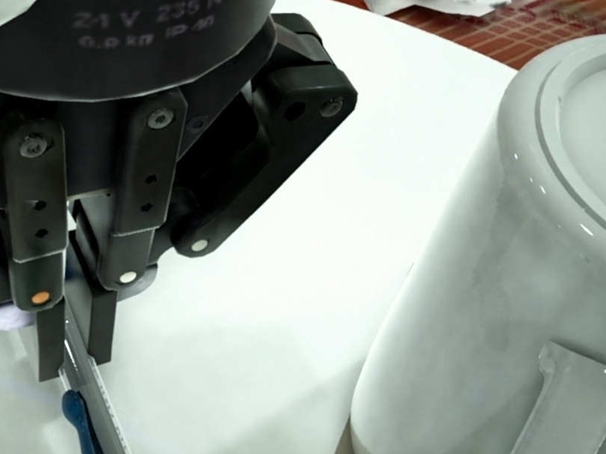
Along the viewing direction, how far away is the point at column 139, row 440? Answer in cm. 28.8
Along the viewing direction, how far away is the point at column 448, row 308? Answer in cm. 23.6
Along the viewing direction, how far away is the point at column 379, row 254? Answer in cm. 35.1
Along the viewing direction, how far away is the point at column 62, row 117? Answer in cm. 20.1
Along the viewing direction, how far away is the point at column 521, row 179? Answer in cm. 20.7
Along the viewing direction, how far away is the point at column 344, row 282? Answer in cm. 34.0
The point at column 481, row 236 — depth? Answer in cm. 22.0
